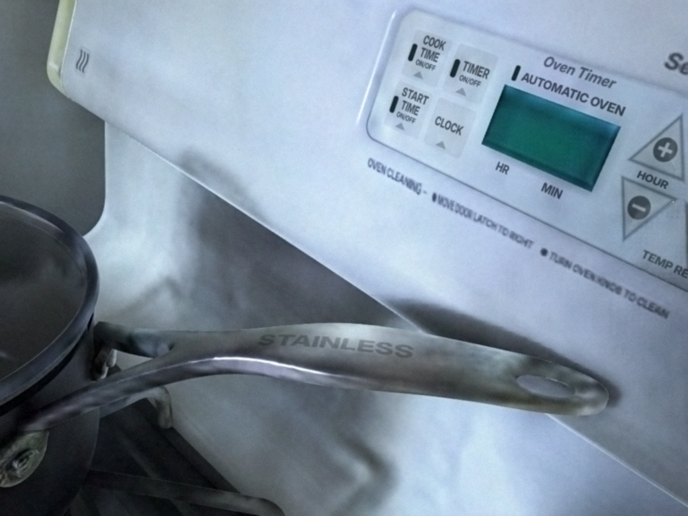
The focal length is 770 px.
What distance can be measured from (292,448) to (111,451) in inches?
3.84

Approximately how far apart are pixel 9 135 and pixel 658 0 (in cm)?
41.6

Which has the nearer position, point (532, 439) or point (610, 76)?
point (610, 76)

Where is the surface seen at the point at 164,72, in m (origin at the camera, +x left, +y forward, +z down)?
(0.090, 0.386, -0.094)

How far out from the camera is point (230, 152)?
1.157 ft

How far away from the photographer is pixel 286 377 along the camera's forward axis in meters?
0.233

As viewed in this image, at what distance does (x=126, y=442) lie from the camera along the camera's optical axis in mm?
402

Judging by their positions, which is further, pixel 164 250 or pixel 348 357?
pixel 164 250

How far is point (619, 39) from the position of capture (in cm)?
23.2

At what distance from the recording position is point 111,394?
0.801 feet

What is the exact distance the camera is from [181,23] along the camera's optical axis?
14.81 inches

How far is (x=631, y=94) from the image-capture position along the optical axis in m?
0.232

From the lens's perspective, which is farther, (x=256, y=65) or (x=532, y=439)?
(x=256, y=65)

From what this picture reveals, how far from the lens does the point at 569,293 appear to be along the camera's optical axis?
0.798 ft

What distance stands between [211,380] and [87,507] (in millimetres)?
93

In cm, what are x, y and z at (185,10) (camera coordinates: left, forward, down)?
(7.7, 37.4, -12.1)

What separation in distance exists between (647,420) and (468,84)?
0.413 feet
